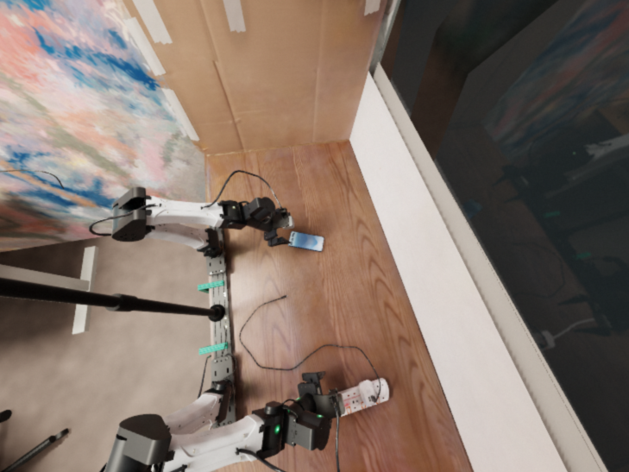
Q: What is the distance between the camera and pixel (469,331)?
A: approx. 63.0 centimeters
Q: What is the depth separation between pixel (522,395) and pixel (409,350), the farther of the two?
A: approx. 32.4 centimeters
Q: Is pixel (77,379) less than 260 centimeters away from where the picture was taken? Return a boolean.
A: true
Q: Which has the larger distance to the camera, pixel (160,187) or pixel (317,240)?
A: pixel (160,187)
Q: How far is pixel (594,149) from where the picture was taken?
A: approx. 35.8 centimeters
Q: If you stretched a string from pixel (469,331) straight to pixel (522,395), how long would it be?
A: approx. 15.9 centimeters
